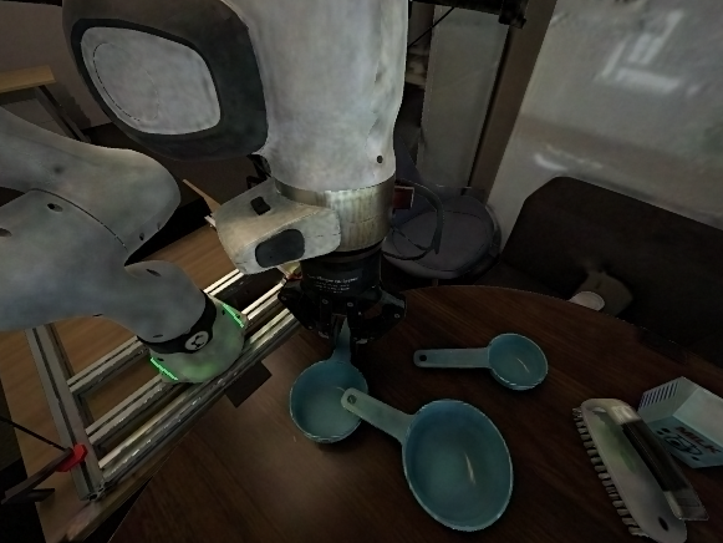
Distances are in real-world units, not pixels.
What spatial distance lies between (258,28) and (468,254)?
1.266m

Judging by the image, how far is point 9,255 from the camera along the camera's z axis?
260 millimetres

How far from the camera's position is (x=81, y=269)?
0.301m

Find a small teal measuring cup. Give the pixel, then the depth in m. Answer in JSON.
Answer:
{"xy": [528, 369], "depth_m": 0.325}

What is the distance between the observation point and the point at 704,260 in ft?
2.763

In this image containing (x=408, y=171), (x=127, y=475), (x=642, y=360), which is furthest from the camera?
(x=408, y=171)

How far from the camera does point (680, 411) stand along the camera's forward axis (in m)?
0.247

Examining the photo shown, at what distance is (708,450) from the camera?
243 millimetres

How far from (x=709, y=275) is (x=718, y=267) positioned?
4.1 centimetres

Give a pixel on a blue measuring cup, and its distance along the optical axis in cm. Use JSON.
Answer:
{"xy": [453, 445], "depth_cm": 28.7}

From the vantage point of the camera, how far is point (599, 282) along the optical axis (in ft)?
3.526

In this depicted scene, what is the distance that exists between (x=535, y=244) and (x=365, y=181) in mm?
1297

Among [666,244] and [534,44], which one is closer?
[666,244]

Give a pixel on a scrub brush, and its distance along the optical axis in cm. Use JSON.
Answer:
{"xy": [662, 514], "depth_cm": 22.7}

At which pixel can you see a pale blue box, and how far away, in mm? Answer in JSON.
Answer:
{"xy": [712, 436], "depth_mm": 236}

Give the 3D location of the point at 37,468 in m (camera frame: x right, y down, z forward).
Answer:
(-0.562, 0.343, 0.504)

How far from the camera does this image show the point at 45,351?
0.607 metres

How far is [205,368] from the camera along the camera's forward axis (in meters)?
0.533

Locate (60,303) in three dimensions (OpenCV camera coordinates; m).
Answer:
(-0.313, 0.032, 0.296)

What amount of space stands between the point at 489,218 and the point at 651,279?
2.200 ft

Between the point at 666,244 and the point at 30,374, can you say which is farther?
the point at 666,244
